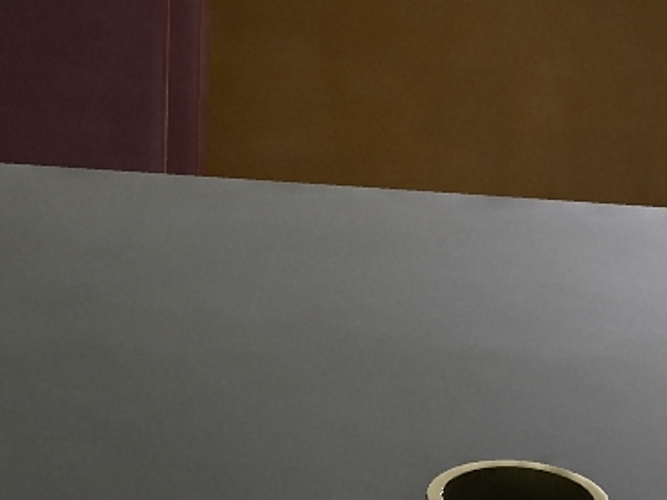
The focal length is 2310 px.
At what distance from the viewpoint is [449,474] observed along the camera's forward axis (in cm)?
25.9

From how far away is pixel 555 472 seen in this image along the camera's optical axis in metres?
0.261

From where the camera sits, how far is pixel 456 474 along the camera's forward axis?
0.259 metres

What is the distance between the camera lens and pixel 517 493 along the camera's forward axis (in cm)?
26.3

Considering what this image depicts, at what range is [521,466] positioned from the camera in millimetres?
262

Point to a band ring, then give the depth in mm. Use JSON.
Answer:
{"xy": [531, 483], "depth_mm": 262}

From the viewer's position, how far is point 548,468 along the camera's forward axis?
0.262 m

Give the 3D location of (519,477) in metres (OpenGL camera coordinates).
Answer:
(0.021, -0.026, -0.262)

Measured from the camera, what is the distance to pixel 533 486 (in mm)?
262

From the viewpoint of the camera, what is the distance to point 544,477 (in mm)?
261
